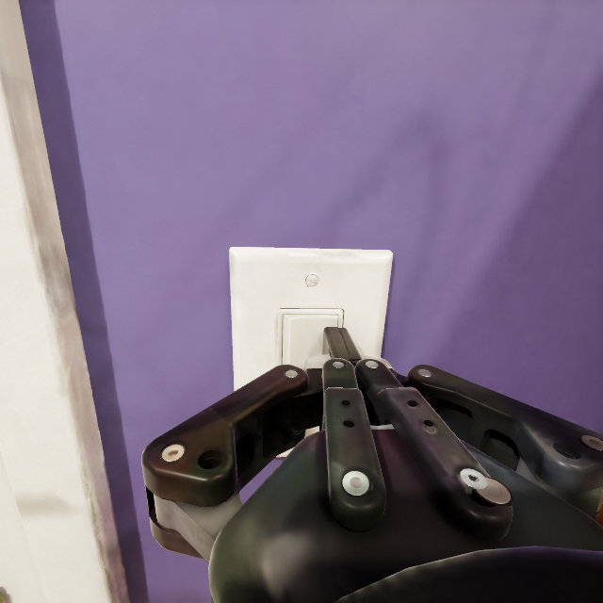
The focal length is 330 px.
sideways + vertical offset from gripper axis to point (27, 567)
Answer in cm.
Left by 19.5 cm / down by 15.8 cm

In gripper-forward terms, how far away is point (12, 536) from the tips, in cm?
1.0 cm

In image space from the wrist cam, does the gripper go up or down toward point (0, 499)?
Down

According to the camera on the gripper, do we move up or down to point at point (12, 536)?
Down

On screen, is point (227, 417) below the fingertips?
Yes

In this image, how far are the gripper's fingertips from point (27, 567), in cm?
25.1 cm

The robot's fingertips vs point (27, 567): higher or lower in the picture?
Higher

